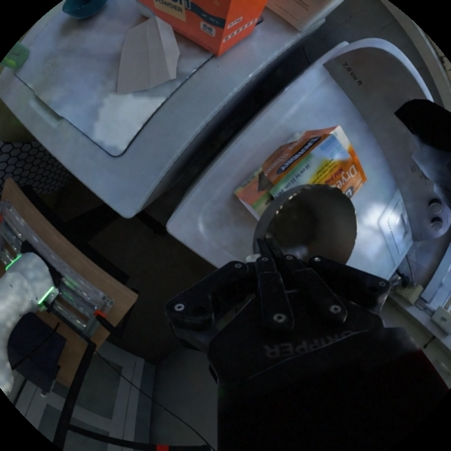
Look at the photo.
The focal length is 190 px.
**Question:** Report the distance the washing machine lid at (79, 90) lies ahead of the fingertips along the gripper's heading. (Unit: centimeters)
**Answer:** 16 cm.

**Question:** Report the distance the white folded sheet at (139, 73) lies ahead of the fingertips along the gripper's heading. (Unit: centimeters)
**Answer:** 17 cm.

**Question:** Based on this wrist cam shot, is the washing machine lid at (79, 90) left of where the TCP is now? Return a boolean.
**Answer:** True

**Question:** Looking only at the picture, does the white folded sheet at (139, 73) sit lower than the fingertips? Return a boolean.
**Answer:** False.

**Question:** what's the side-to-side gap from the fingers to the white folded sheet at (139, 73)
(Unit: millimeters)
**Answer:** 189 mm left.

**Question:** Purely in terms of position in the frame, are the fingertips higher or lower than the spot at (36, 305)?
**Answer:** Higher.

